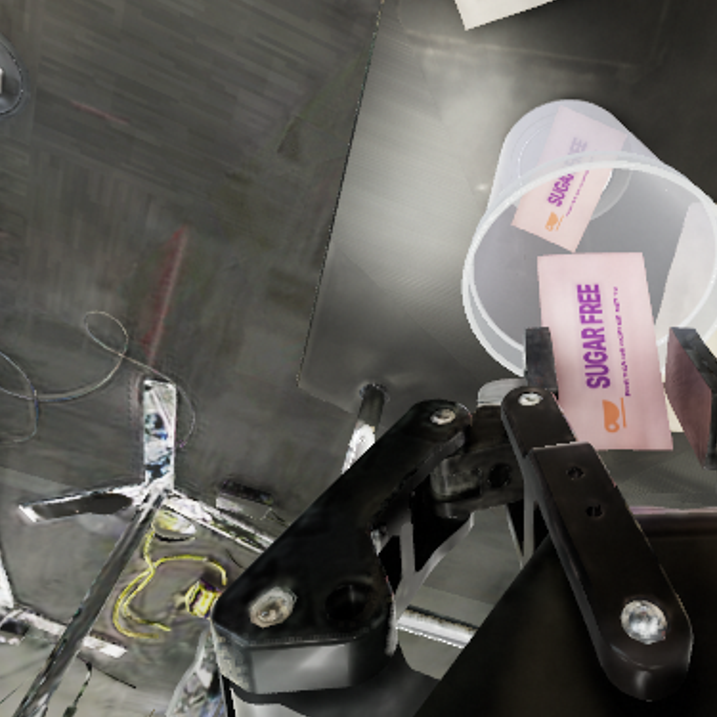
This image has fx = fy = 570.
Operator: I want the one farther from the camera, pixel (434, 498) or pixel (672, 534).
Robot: pixel (434, 498)
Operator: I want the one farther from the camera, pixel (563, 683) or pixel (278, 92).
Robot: pixel (278, 92)
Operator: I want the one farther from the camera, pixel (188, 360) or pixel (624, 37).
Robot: pixel (188, 360)
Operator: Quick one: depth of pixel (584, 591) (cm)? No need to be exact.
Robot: 8 centimetres
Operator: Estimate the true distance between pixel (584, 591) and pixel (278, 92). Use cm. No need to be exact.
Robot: 135 centimetres
